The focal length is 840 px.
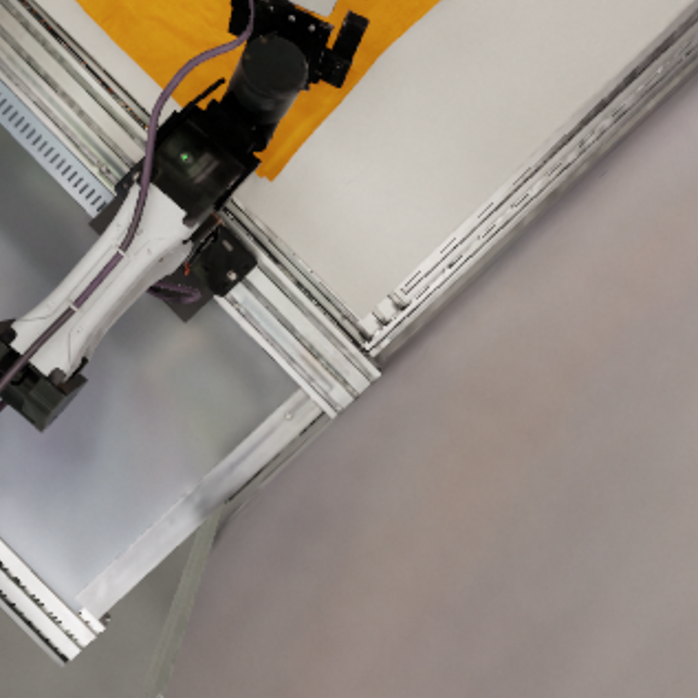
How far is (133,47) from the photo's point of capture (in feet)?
3.325

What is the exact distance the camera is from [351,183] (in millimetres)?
1063

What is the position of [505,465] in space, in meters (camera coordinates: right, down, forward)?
(0.112, 0.082, 0.652)

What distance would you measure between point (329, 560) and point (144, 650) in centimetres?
145.8

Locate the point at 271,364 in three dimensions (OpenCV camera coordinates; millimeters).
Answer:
(-103, 17, 1116)

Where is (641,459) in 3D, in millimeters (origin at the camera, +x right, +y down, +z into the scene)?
(168, 60, 523)

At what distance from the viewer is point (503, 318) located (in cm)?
92.1

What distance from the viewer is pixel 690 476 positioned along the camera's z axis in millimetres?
476

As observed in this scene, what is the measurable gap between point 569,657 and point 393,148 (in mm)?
731

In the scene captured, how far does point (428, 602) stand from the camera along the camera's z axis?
0.588 meters

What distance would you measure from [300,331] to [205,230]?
0.781 ft

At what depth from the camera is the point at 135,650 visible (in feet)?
6.757

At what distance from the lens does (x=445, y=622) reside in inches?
21.77

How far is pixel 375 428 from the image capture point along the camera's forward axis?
970 mm

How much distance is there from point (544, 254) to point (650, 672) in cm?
64.2

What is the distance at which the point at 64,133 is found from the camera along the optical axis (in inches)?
41.26
